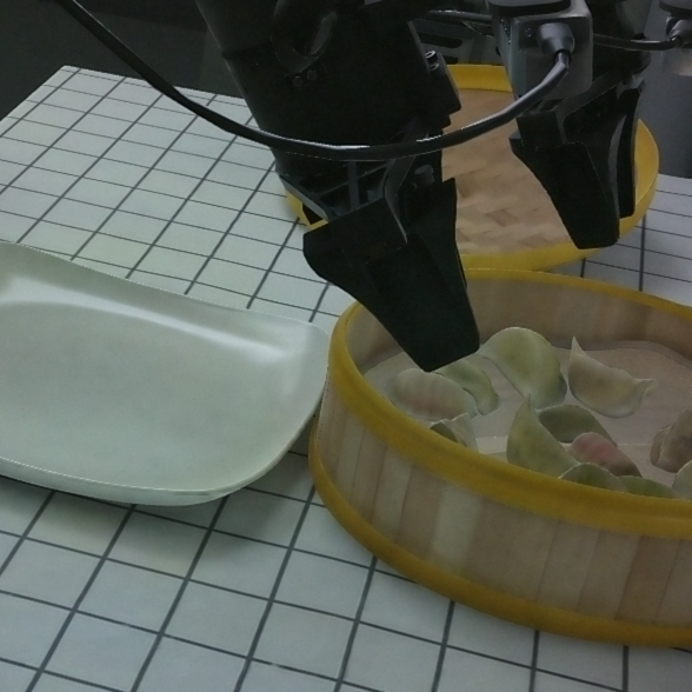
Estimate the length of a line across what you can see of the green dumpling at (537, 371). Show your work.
Real size ≈ 5.1 cm
Edges: (496, 333), (564, 396)
Size in pixels = √((564 − 496)² + (396 − 333)²) = 93 px
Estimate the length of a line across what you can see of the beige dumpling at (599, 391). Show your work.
Real size ≈ 2.4 cm
Edges: (591, 409), (612, 368)
Size in pixels = √((612 − 591)² + (409 − 368)²) = 46 px
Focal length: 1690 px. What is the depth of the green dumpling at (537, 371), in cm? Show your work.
Distance = focal length × real size ÷ size in pixels = 1690 × 5.1 ÷ 93 = 92.7 cm
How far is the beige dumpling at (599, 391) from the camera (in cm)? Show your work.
Distance = focal length × real size ÷ size in pixels = 1690 × 2.4 ÷ 46 = 88.2 cm
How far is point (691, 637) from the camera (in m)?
0.766
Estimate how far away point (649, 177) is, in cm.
116.1
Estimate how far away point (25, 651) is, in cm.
70.7
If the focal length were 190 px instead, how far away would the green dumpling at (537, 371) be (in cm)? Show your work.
Distance = focal length × real size ÷ size in pixels = 190 × 5.1 ÷ 93 = 10.4 cm
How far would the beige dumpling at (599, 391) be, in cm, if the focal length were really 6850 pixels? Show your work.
Distance = focal length × real size ÷ size in pixels = 6850 × 2.4 ÷ 46 = 357.4 cm
